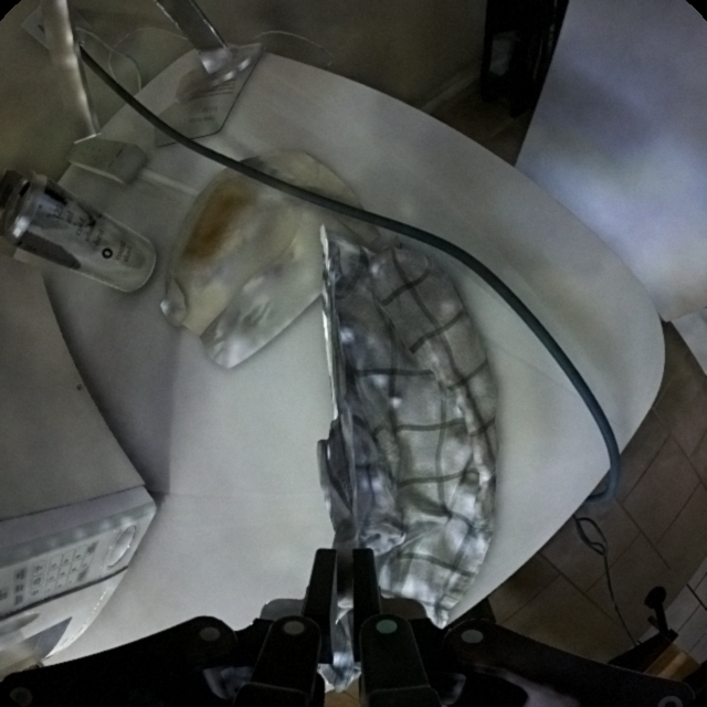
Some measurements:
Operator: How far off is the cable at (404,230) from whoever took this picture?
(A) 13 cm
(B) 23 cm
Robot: (B)
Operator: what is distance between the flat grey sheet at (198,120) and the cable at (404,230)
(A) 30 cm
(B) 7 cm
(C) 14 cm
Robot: (A)
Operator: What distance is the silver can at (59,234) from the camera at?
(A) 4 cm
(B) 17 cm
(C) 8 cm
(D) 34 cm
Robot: (B)
